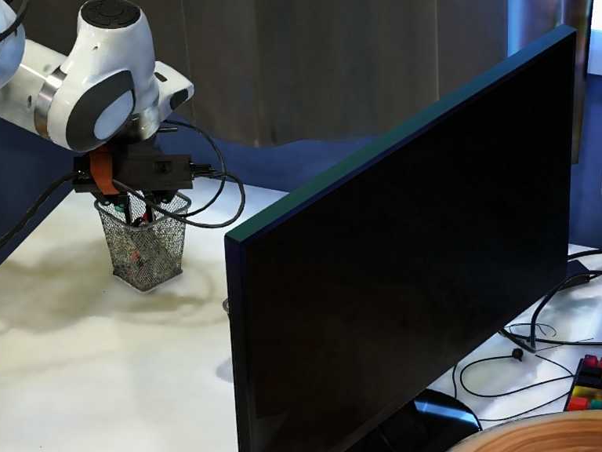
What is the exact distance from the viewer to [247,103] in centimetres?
243.9

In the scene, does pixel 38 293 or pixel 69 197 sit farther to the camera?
pixel 69 197

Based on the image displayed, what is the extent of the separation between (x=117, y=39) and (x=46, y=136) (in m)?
0.136

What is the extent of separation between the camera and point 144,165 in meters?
2.244

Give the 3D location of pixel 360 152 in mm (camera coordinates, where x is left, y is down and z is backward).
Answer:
(-58, -71, -1859)

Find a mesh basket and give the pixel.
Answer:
(146, 286)

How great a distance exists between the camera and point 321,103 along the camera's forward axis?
245.3 cm

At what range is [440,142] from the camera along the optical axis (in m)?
1.939

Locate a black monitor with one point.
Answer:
(471, 251)

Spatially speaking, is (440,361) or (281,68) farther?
(281,68)

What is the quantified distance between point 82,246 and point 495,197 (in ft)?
2.266

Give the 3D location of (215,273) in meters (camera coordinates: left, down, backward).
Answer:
(0.111, 0.061, -2.468)

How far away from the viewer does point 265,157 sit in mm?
2633

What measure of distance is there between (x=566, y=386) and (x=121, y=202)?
1.954ft

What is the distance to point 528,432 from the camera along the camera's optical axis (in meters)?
2.063

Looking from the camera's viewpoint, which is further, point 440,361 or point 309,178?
point 309,178

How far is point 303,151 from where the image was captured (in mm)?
2605

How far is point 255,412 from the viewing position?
183.1 centimetres

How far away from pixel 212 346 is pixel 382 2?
47.8cm
